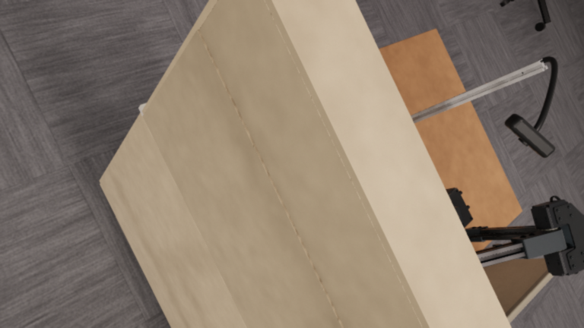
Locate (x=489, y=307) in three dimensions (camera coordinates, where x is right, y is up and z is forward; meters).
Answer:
(0.184, -0.134, 0.391)

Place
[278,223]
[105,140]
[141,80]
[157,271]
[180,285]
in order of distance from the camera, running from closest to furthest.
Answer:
[278,223], [180,285], [157,271], [105,140], [141,80]

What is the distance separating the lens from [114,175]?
1023 mm

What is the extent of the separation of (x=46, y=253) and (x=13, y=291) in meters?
0.11

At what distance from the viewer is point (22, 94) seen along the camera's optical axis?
1.18 metres

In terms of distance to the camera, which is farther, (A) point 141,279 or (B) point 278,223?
(A) point 141,279

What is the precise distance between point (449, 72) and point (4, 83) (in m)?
1.26

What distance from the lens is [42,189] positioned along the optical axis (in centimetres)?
115.6

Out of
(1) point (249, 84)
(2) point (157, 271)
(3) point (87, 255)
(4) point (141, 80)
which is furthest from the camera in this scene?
(4) point (141, 80)

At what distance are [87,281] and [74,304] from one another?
0.209 feet

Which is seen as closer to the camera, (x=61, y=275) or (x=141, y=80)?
(x=61, y=275)

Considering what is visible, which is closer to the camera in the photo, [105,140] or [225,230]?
[225,230]

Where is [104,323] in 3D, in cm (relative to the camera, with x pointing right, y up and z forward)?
(-51.8, -44.0, 116.0)

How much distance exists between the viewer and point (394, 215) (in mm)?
358

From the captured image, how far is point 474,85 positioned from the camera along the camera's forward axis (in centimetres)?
228.7

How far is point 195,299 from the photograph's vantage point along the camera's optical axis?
88.7 centimetres

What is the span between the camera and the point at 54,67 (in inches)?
48.88

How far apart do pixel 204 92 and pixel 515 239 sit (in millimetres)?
479

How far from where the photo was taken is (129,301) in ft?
3.95

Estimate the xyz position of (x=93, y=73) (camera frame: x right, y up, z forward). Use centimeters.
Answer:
(-61.3, 28.0, 129.3)

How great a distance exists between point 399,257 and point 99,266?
42.06 inches

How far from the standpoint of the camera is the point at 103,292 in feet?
3.85

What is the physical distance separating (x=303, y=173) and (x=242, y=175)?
116mm
